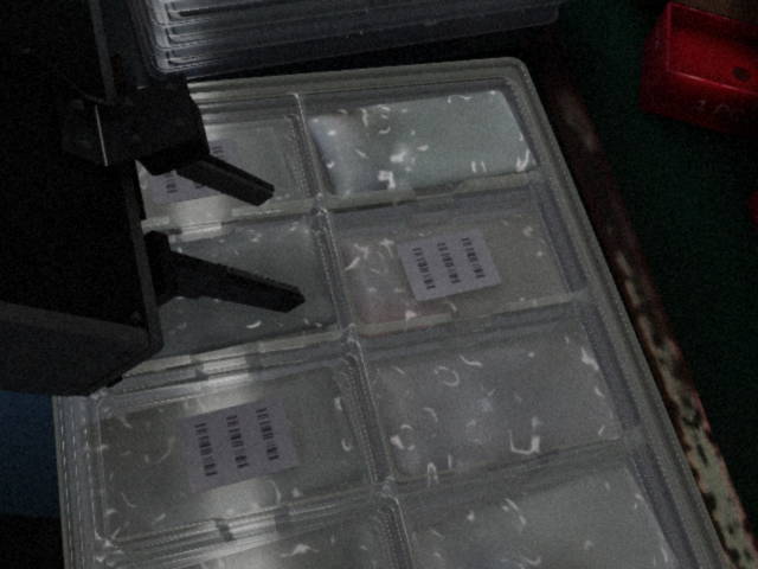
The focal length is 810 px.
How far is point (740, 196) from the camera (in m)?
0.574
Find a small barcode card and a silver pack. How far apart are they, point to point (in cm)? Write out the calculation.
Small barcode card: pixel (447, 267), depth ≈ 45.4 cm
Silver pack: pixel (449, 142), depth ≈ 47.9 cm
Gap in the image plane ≈ 7.4 cm
Depth gap = 47.9 - 45.4 = 2.5 cm
Distance = √(gap in the image plane² + depth gap²) = √(7.4² + 2.5²) = 7.8 cm
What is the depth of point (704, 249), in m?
0.547
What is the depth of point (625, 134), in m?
0.584
